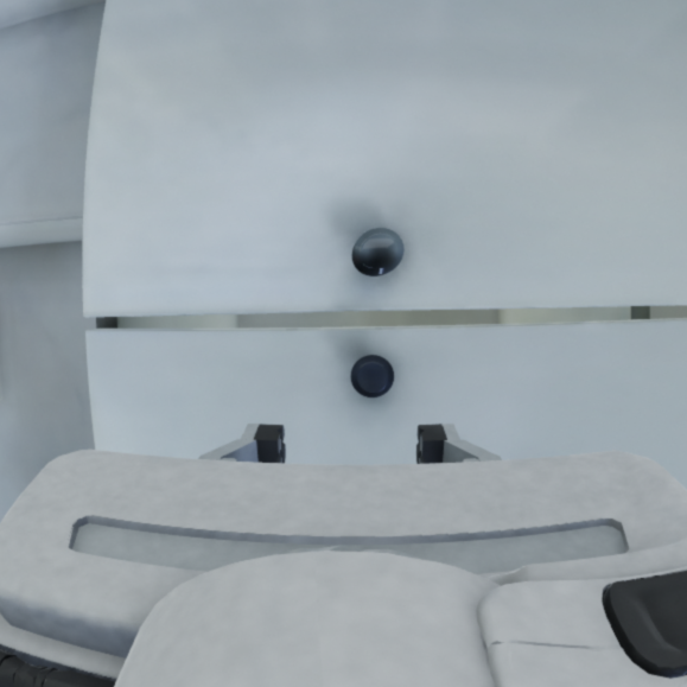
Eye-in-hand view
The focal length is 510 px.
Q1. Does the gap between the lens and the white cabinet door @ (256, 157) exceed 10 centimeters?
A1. Yep

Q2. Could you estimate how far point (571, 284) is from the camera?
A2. Approximately 30.0 centimeters

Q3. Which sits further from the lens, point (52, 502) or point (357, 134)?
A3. Point (357, 134)

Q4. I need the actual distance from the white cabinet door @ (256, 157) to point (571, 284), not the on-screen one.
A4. Approximately 21.5 centimeters

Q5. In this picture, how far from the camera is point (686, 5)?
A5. Approximately 26.8 centimeters

